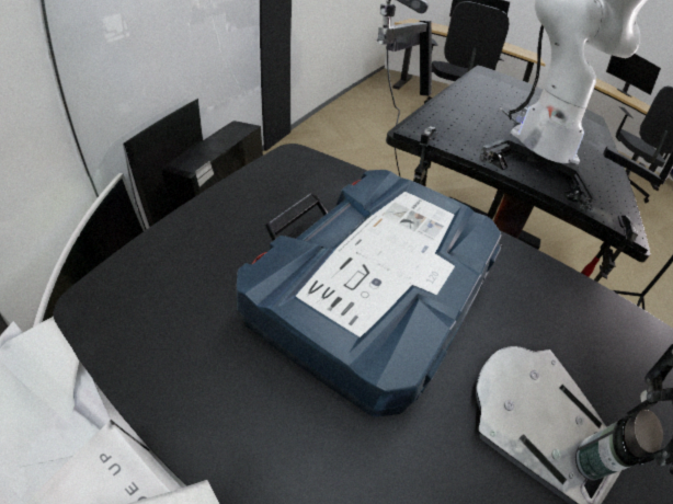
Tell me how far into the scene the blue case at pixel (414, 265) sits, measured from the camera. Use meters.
Around 0.471 m.
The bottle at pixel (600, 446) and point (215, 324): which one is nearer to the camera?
I'd say the bottle at pixel (600, 446).
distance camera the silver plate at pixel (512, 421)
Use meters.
0.379 m from the camera.
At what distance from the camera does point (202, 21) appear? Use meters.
It's 1.297 m away.
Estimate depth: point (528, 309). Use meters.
Looks like 0.539 m.
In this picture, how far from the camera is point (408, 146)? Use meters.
It's 0.762 m away.
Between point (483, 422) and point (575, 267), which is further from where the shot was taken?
That's point (575, 267).
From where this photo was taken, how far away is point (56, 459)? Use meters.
Somewhere near 0.317 m.
